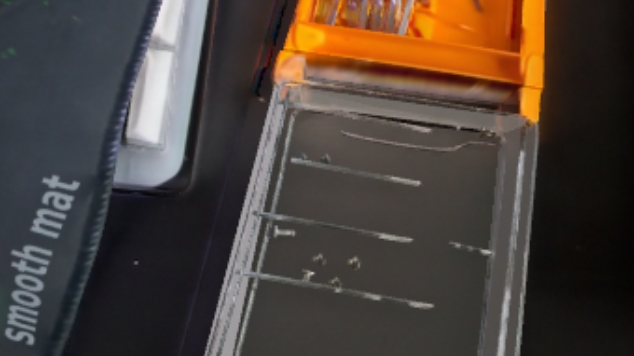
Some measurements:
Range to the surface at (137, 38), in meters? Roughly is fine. Around 0.38 m
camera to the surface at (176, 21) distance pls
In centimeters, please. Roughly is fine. Around 39 cm
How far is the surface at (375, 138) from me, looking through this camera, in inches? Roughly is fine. Around 15 in
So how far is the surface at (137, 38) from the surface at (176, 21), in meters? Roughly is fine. Around 0.02 m
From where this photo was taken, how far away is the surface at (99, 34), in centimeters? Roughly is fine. Around 38 cm
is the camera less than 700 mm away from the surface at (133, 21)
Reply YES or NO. YES
